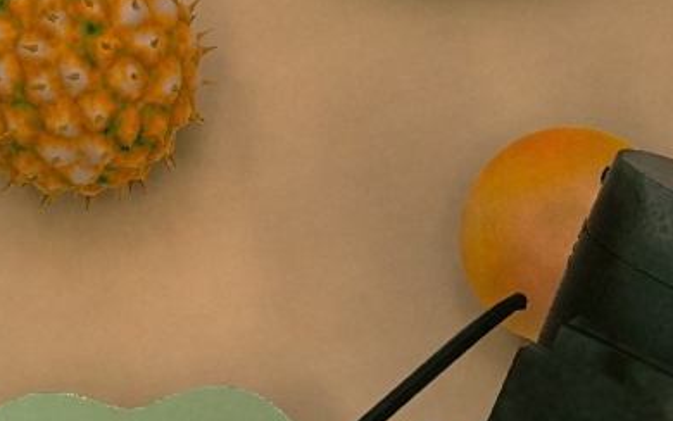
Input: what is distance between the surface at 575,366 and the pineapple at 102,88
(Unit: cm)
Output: roughly 32.4 cm
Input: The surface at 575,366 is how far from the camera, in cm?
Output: 66.1 cm.
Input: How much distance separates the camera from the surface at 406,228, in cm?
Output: Estimated at 99.2 cm.
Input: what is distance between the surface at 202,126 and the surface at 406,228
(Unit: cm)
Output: About 8.6 cm, straight-line.
